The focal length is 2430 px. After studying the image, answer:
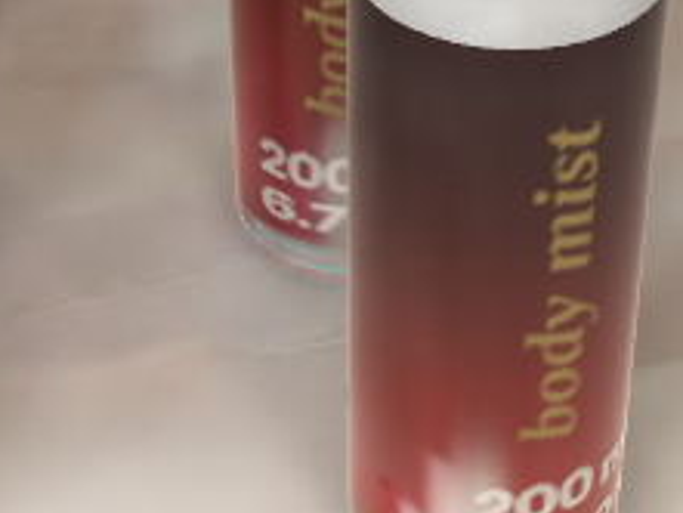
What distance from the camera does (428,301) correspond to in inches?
14.48

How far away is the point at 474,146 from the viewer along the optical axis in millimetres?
345

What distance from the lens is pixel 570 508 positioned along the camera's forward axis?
39.9cm

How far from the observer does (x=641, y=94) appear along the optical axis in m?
0.350

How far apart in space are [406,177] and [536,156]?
0.021 m

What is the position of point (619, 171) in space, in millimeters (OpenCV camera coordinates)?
(41, -12, 356)

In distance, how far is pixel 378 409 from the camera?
15.42 inches

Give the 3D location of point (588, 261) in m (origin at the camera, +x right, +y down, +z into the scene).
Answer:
(0.037, 0.001, 0.363)

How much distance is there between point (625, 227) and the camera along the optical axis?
0.366 meters

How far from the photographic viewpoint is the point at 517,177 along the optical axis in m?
0.348

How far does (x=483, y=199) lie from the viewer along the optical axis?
13.82 inches

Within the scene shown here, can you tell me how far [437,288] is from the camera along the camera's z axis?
365mm

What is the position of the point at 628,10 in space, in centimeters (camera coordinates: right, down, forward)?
(4.0, -3.4, 33.6)
